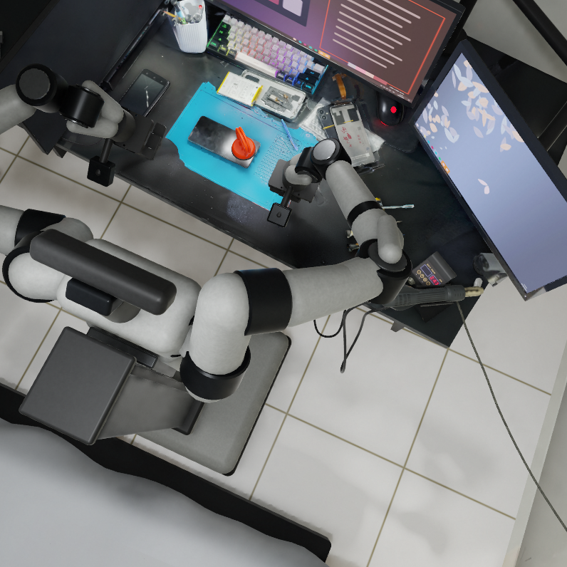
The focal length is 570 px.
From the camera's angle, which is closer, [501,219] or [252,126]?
[501,219]

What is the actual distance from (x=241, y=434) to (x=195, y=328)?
1.079 metres

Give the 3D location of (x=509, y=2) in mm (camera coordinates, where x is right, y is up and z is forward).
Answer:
(575, 714, 1430)

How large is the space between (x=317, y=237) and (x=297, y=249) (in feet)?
0.184

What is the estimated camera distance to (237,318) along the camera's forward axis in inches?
28.46

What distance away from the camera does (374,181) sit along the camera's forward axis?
54.39 inches

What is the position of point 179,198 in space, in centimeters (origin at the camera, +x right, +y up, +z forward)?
(-24.5, 20.1, 135.0)

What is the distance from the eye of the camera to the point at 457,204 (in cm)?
137.8

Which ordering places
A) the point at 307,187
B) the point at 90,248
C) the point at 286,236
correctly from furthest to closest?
the point at 286,236
the point at 307,187
the point at 90,248

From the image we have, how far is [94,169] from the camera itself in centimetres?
101.2

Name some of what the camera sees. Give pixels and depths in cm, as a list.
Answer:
- silver phone back cover (298,101): 140.5 cm
- monitor (536,227): 105.2 cm

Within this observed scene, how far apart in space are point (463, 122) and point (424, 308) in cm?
40.9

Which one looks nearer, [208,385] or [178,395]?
[208,385]

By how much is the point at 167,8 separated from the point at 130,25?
0.140 metres

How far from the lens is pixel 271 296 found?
2.422ft

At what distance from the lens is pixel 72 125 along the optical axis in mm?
911

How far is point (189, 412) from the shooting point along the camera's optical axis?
1691mm

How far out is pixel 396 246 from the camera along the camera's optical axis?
2.795 ft
